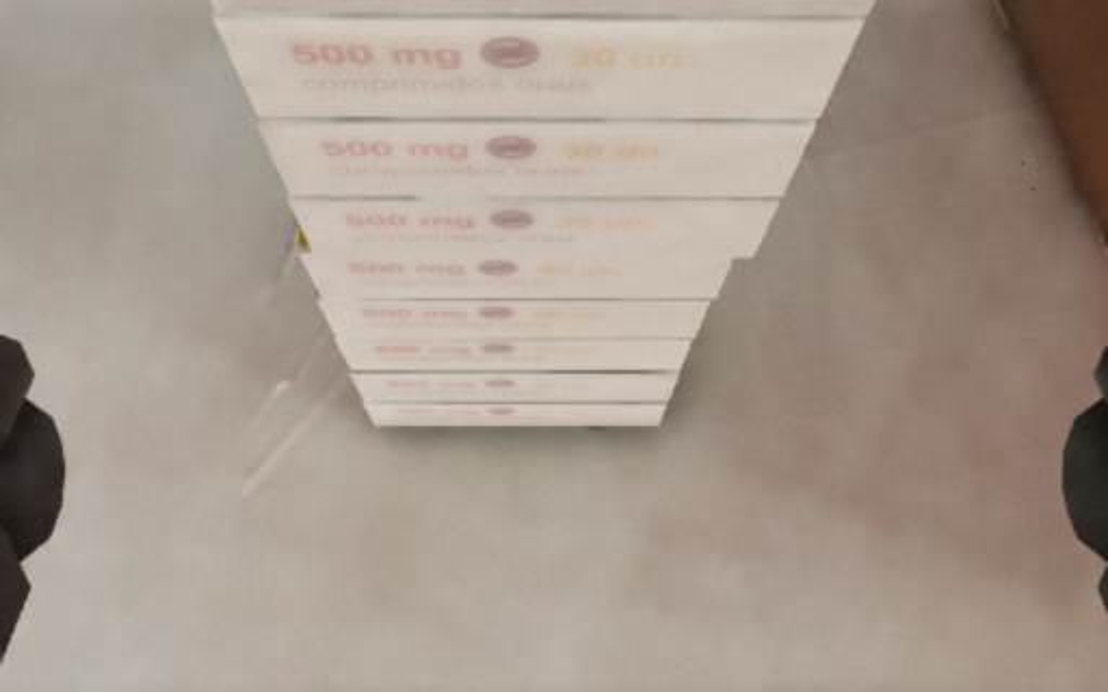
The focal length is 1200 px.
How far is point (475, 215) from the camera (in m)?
0.174
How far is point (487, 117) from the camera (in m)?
0.149
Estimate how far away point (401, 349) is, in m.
0.239
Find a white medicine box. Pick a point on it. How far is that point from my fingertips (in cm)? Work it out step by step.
Where the fingertips would meet: at (563, 384), depth ≈ 9.1 cm
White medicine box: at (555, 219), depth ≈ 17.6 cm
Ahead = object depth - fingertip depth = 17.6 - 9.1 = 8.5 cm
Right of the fingertips ≈ -0.1 cm
Down from the fingertips ≈ -2.1 cm
Straight-line distance = √(ahead² + right² + down²) = √(8.5² + (-0.1)² + (-2.1)²) = 8.8 cm
